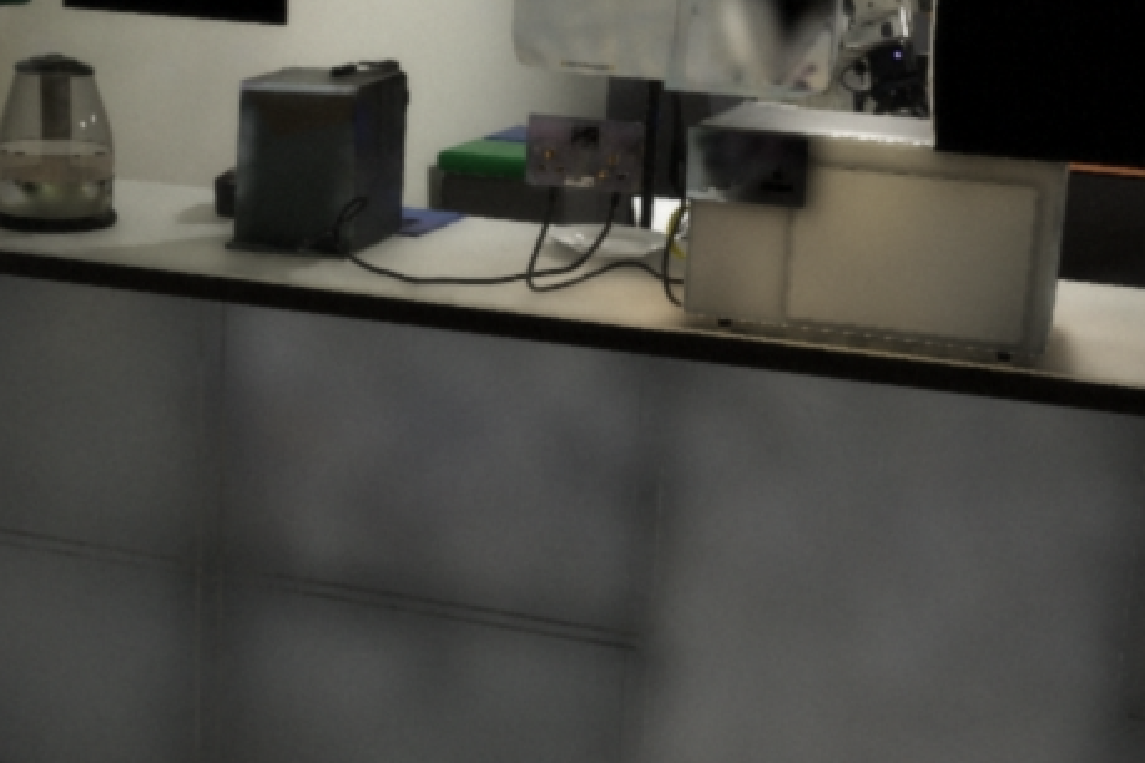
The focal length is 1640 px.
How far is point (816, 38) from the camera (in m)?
1.895
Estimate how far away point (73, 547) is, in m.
2.270
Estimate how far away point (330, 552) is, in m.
2.174
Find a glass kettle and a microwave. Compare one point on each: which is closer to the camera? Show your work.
Glass kettle: at (41, 190), depth ≈ 231.3 cm
Microwave: at (994, 220), depth ≈ 188.7 cm
Depths: 188.7 < 231.3
Answer: microwave
